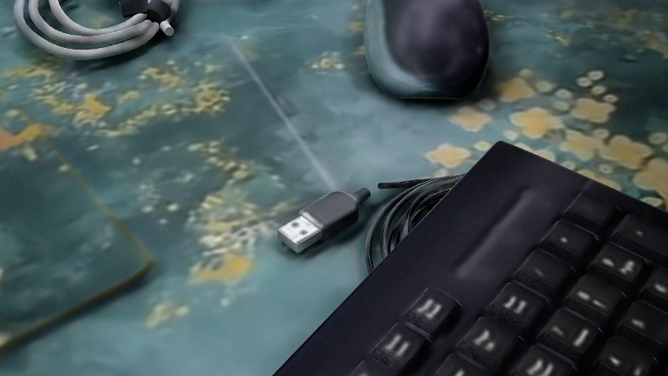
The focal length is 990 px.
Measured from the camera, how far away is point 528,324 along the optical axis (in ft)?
1.020

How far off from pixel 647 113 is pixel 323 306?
0.193m

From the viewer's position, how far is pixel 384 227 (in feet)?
1.236

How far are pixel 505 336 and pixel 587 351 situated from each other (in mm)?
25

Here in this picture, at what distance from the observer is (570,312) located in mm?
315

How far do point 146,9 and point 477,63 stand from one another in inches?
6.48

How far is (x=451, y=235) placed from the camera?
1.125 feet

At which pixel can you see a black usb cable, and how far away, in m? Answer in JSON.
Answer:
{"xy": [319, 216], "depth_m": 0.382}

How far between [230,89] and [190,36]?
5.2cm

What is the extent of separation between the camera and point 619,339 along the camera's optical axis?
1.010ft

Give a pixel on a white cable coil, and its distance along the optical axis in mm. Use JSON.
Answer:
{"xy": [147, 18], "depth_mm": 490}

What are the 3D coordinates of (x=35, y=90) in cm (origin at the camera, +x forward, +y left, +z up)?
(45.9, 13.9, 4.5)

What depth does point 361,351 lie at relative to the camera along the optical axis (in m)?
0.304

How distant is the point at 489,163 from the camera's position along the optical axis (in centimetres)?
37.3

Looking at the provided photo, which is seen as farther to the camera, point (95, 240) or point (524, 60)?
point (524, 60)

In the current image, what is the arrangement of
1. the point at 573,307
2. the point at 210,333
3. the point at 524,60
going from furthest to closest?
the point at 524,60 > the point at 210,333 > the point at 573,307

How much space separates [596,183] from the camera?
1.203 feet

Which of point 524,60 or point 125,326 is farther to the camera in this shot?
point 524,60

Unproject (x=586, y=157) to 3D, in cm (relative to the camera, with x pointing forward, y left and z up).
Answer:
(42.7, -10.9, 1.3)
